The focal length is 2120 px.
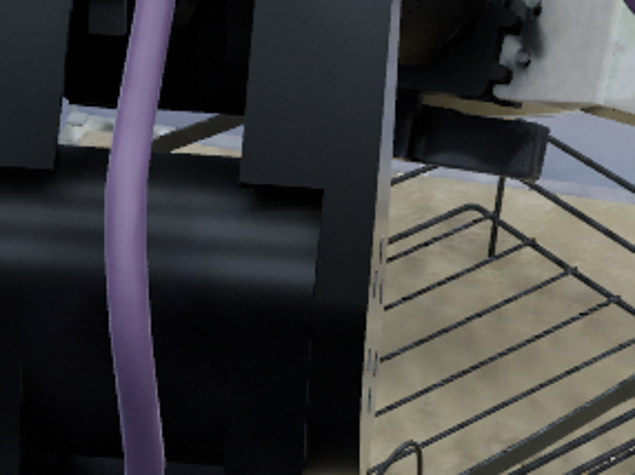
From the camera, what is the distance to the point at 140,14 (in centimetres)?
39.5

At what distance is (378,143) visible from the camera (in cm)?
39.5

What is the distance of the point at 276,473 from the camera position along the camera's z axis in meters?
0.40

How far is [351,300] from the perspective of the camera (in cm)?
39.0

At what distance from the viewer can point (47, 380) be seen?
0.40 m

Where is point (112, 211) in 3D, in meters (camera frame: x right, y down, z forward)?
(-0.036, -0.005, 0.374)

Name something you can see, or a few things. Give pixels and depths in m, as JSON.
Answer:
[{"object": "black wire dish rack", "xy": [560, 431], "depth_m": 0.807}]

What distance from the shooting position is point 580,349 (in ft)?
3.37

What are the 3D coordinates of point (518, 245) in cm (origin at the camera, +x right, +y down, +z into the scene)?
(10.0, 0.4, 105.4)

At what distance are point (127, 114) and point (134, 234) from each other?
2.6cm

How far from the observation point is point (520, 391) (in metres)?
1.00

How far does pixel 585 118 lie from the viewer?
1.16 meters
